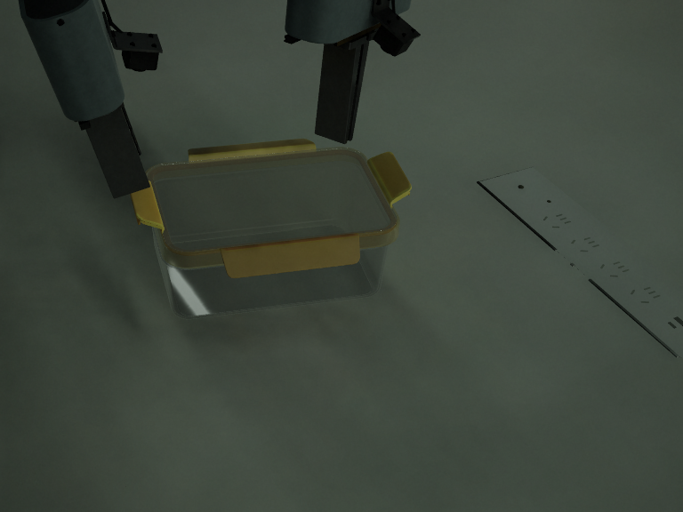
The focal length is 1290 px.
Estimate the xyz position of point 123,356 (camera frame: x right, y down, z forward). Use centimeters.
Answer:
(-17.2, 7.9, 101.3)

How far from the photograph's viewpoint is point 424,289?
3.629 ft

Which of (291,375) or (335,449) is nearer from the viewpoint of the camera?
(335,449)

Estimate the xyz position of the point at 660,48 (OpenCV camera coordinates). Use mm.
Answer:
(375, -244, 1512)

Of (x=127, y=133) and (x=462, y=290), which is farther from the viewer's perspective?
(x=462, y=290)

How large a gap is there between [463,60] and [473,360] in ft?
1.715

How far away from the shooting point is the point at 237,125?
1311 mm

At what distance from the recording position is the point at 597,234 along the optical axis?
1.189 metres

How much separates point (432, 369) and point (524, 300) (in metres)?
0.127

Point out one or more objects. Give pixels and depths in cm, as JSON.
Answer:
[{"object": "clear storage box", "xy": [333, 194], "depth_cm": 107.8}]

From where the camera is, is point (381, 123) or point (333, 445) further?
point (381, 123)

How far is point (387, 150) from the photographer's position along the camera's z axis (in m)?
1.288

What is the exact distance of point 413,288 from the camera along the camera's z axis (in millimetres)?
1106

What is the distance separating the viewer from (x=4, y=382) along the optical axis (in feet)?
3.215

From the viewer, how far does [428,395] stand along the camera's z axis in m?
0.997

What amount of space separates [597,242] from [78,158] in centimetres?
50.0

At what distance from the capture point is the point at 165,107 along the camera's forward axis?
1333mm

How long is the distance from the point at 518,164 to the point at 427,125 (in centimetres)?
11.1
